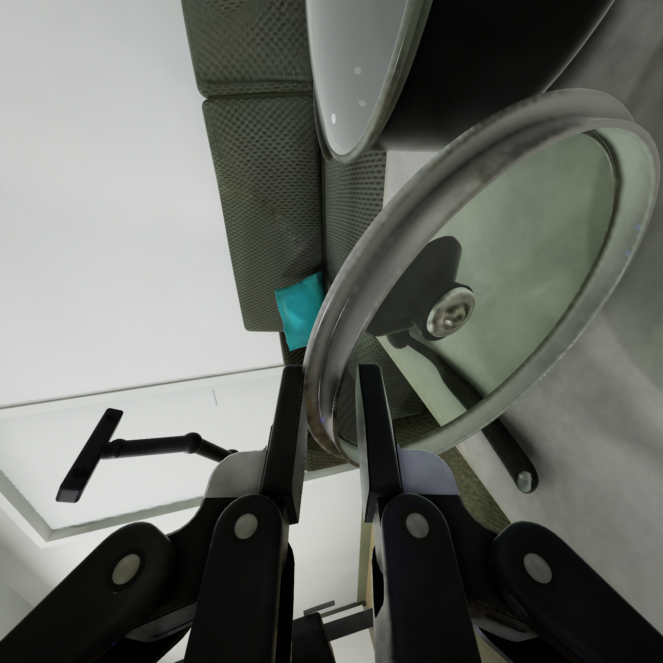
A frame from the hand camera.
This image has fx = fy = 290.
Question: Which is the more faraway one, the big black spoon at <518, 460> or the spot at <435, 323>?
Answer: the big black spoon at <518, 460>

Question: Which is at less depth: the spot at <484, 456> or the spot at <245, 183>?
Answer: the spot at <484, 456>

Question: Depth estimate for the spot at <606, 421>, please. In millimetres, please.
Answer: ~168 mm

